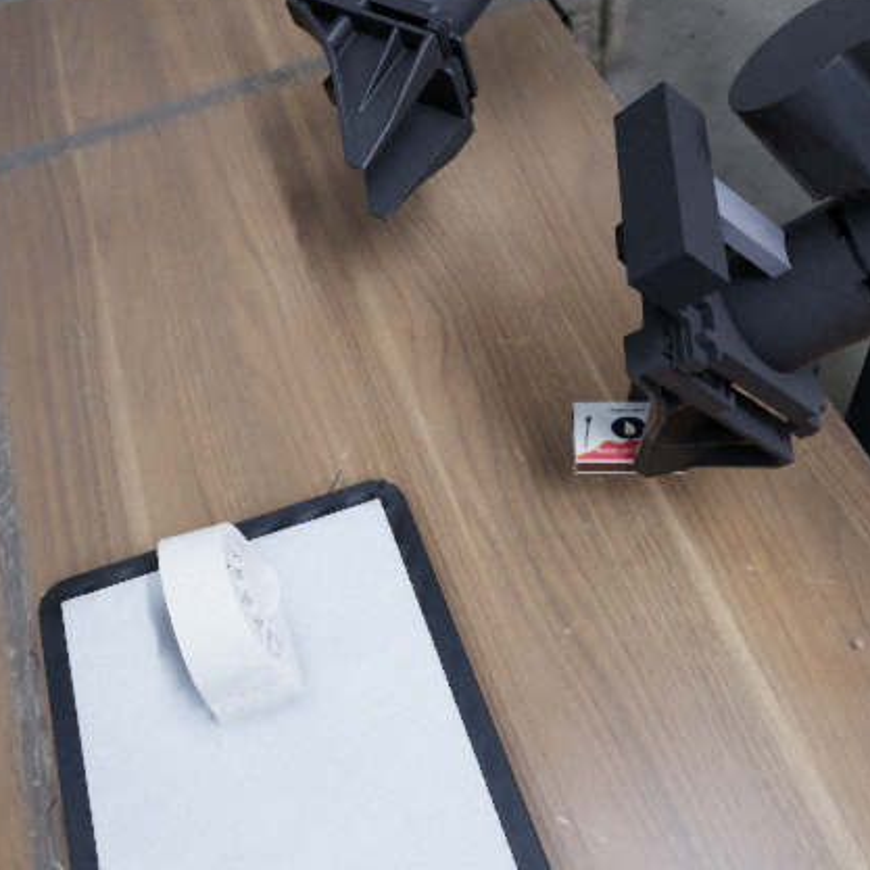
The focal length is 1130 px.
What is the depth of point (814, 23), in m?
0.406
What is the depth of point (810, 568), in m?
0.575
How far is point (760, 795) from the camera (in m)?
0.516
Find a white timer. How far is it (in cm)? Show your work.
Pixel: (251, 674)
Edges: (202, 529), (263, 711)
Size in pixels = sqrt((263 - 202)**2 + (711 - 529)**2) = 192 px
Physical size ~ 10.0 cm
Distance = focal length * physical size / size in pixels = 1130 * 10.0 / 192 = 58.9 cm
